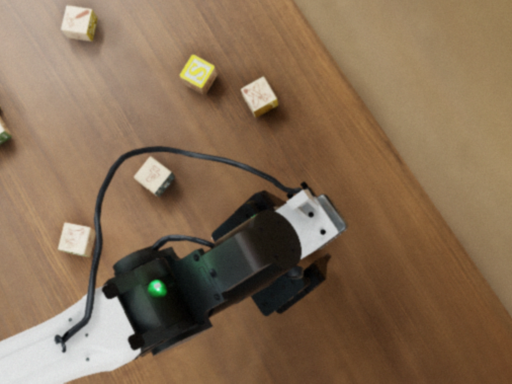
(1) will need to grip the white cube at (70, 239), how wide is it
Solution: 35 millimetres
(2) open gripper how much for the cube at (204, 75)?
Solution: 37 millimetres
